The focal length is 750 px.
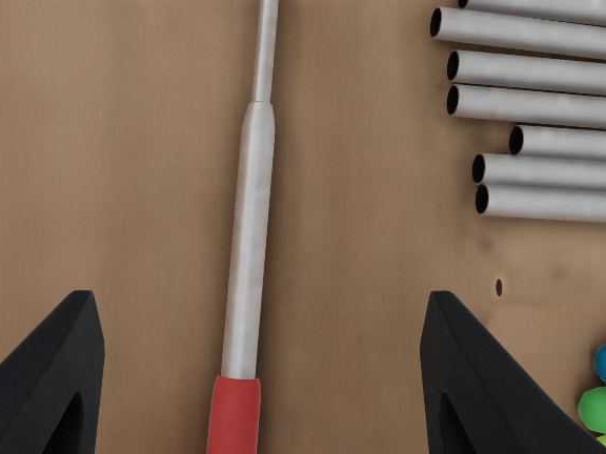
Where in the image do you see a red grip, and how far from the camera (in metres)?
[241,429], 0.194 metres

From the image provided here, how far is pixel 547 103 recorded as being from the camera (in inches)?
8.71

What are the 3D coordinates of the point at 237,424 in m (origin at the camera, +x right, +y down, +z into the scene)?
(-0.017, 0.051, 0.194)

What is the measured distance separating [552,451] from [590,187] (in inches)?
6.46

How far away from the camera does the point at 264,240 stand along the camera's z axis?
0.203 metres

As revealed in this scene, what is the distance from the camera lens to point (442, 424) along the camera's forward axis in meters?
0.106

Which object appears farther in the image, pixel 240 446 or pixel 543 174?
pixel 543 174

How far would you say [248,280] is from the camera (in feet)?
0.655

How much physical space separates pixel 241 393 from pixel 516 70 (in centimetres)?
12.1

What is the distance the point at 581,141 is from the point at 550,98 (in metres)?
0.016

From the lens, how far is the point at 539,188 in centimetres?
22.1

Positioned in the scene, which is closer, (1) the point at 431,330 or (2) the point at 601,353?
(1) the point at 431,330

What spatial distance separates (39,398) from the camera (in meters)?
0.086

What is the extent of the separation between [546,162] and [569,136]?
0.035ft

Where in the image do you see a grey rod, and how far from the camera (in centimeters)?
(239, 348), 19.8 centimeters

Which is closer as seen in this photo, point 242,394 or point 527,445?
point 527,445

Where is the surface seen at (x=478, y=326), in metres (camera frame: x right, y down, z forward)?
(0.023, 0.013, 0.101)

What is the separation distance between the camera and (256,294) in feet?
0.658

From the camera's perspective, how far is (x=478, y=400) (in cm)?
8.9
